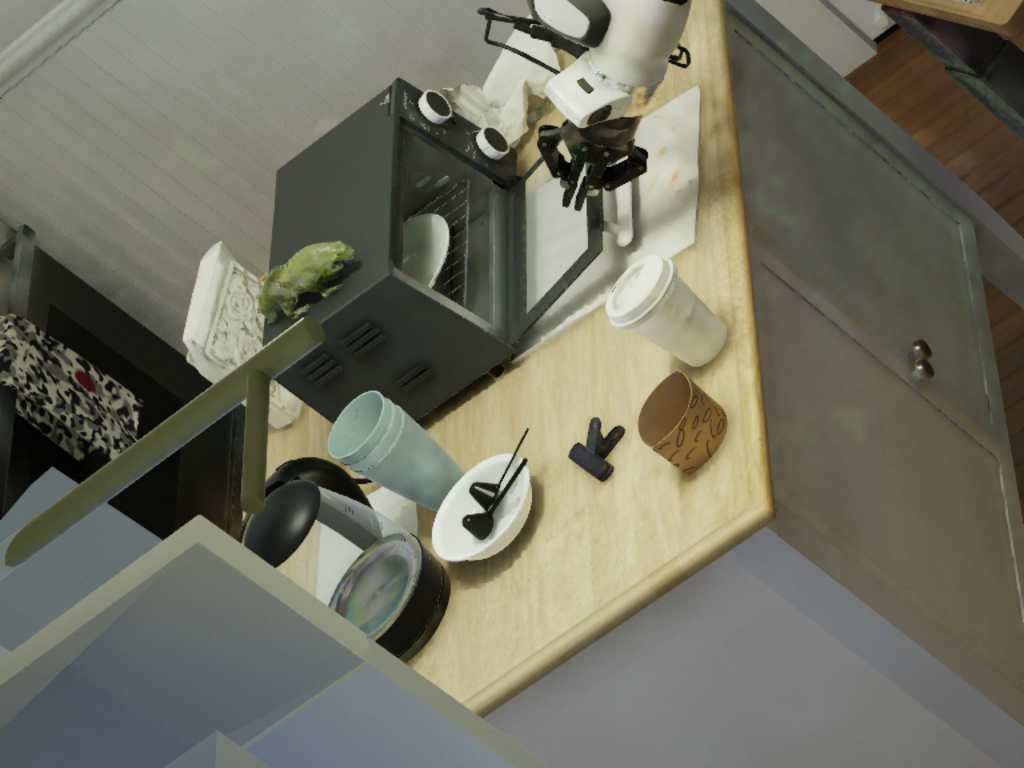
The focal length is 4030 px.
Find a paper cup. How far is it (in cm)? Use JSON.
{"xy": [691, 320], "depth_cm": 433.3}
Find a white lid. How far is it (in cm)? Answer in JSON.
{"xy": [651, 279], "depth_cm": 431.4}
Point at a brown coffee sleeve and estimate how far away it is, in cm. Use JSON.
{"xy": [692, 420], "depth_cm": 424.0}
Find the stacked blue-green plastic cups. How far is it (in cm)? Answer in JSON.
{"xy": [414, 462], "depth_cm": 451.5}
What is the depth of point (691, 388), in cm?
424.9
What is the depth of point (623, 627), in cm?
428.1
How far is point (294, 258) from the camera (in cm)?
461.6
